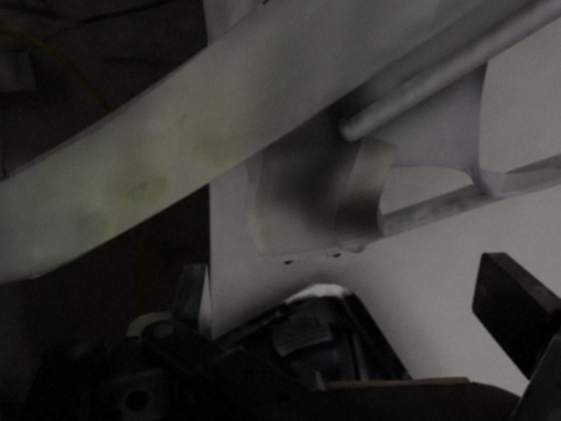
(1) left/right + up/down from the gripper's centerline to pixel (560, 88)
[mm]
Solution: 132 to the right, 46 up
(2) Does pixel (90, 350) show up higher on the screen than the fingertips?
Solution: no
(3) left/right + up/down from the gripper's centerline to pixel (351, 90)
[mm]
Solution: 3 to the right, 56 up
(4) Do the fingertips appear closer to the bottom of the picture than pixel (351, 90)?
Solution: yes
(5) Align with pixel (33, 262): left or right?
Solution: left
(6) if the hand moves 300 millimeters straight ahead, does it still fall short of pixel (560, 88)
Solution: no
